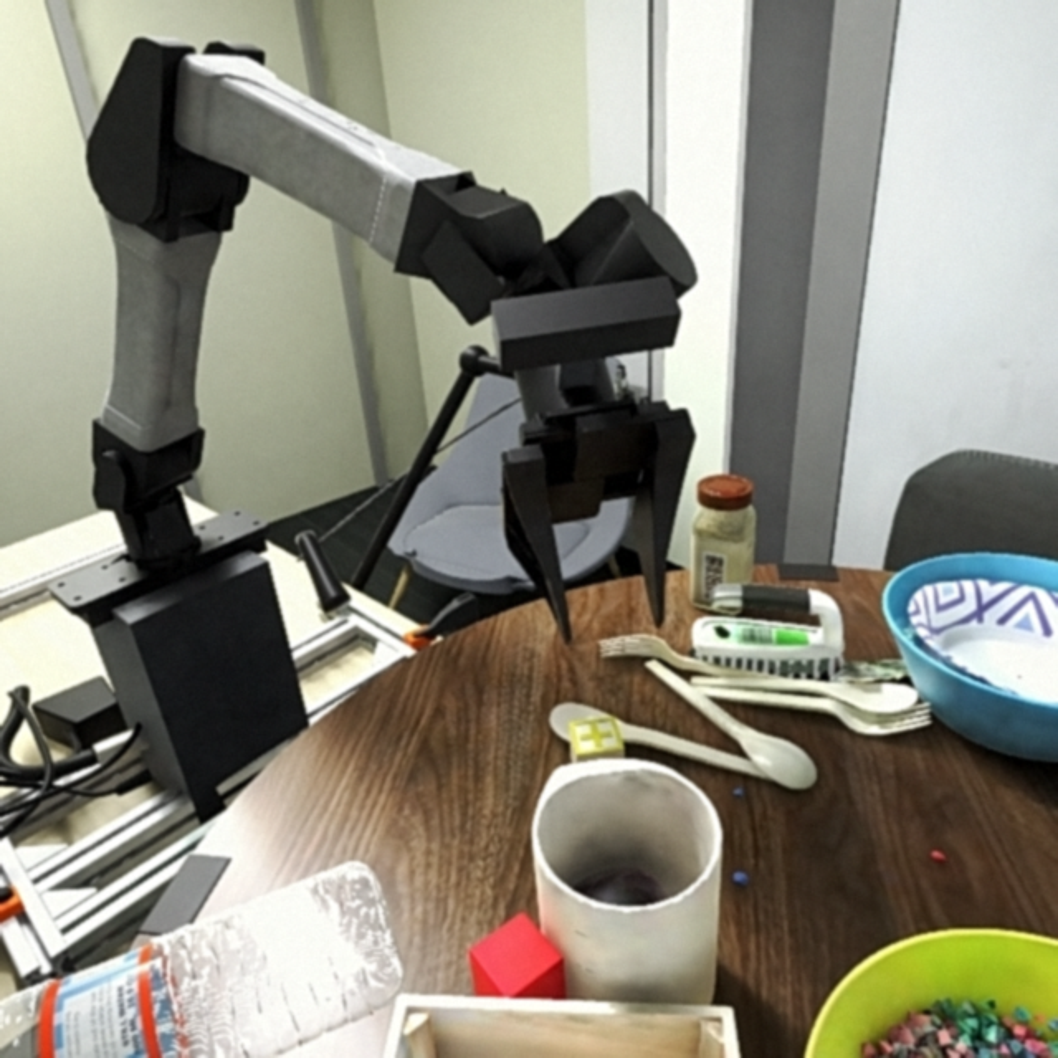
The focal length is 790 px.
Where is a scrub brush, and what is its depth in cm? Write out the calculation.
Position in the image: (824, 642)
Opposite edges: (704, 617), (842, 640)
Size in pixels = √((842 − 704)² + (640 − 617)²) = 140 px
Actual size ≈ 9.7 cm
Distance from the camera = focal length × actual size ÷ size in pixels = 790 × 9.7 ÷ 140 = 54.7 cm
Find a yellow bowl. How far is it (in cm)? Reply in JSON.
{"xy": [1022, 954], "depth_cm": 31.5}
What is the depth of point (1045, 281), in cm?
161.2
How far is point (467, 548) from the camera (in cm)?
231.7
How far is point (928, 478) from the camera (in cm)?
161.7
